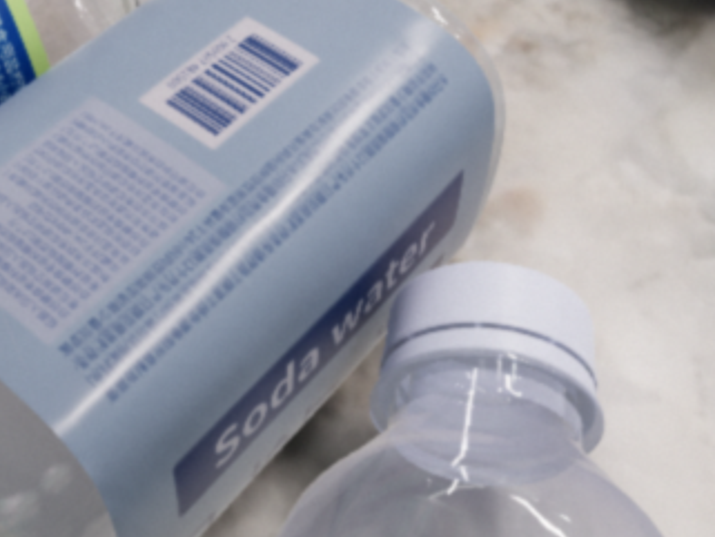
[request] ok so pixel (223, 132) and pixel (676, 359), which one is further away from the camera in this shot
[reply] Pixel (676, 359).
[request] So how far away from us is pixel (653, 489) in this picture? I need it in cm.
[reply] Around 19.7 cm.
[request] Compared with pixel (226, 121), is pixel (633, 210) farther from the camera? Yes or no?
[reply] Yes.
